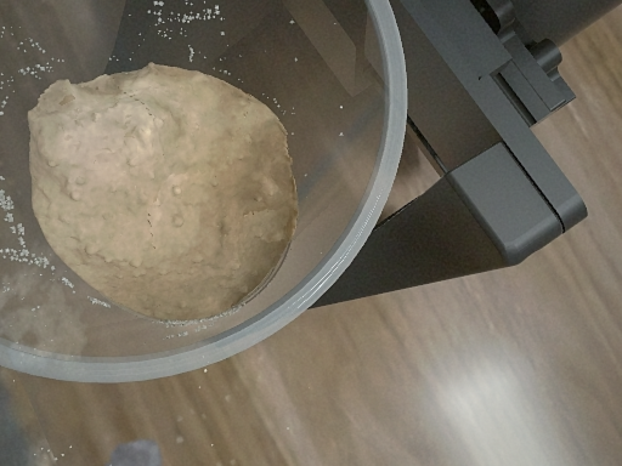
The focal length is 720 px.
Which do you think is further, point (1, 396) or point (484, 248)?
point (1, 396)

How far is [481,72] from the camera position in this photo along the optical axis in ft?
0.43

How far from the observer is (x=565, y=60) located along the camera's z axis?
257mm

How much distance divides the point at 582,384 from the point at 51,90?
0.606 ft

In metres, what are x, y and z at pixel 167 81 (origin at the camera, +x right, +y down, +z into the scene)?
(-0.039, -0.040, 0.193)

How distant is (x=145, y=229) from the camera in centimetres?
19.1

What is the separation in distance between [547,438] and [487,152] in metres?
0.14

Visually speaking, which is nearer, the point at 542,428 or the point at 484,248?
the point at 484,248

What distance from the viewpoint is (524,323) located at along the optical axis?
23.9 cm

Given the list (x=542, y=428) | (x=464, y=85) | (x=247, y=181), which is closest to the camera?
(x=464, y=85)

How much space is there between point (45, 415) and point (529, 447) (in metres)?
0.15

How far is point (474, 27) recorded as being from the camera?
13.3cm

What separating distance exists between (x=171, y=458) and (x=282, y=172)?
0.10 m

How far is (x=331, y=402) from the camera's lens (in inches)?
9.08

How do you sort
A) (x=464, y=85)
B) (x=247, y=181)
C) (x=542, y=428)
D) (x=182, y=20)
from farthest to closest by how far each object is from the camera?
(x=542, y=428), (x=247, y=181), (x=182, y=20), (x=464, y=85)

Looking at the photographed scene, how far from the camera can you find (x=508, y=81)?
0.14 metres

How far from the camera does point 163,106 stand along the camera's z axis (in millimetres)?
188

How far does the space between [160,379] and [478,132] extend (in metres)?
0.14

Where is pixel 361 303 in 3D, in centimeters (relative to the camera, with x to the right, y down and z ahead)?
(1.7, 2.3, 23.7)

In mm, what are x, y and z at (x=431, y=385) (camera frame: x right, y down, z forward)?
(39, 49, 234)

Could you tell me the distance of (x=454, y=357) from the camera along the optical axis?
0.774 feet

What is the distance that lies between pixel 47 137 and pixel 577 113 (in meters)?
0.18
